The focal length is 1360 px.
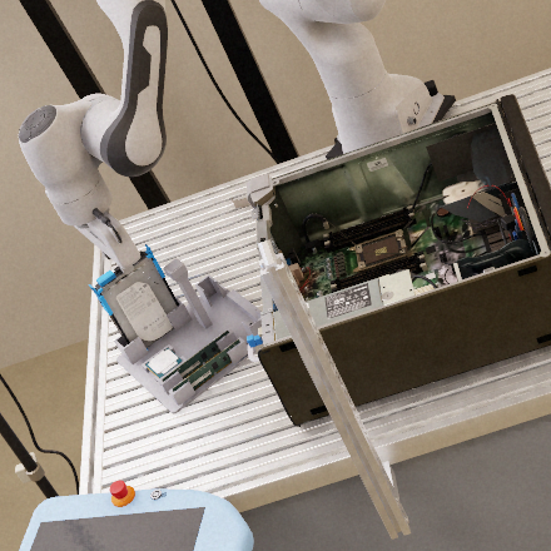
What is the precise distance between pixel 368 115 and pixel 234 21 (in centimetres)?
80.8

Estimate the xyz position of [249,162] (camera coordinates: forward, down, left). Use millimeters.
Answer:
(3492, -292, 66)

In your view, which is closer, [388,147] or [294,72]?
[388,147]

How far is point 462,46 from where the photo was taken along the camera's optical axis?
10.919ft

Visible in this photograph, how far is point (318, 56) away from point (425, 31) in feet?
3.377

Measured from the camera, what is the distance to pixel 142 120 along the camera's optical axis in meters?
2.008

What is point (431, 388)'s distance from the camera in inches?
78.58

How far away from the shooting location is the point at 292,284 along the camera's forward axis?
165.0 cm

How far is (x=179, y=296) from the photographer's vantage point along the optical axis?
239.7cm

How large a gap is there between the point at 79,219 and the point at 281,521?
0.556m

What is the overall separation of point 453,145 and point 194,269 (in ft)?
1.785

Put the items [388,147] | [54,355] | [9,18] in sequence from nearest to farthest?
[388,147], [9,18], [54,355]

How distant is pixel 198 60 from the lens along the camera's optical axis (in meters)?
3.302

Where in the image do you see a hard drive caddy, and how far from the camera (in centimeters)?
(138, 301), 225.2 centimeters

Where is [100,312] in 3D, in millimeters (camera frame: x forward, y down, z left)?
(2463, 67, 315)

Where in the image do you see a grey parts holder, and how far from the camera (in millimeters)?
[207, 323], 2282 millimeters

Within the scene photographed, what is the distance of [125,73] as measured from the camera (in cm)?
200.1

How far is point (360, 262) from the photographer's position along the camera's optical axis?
222.4 centimetres
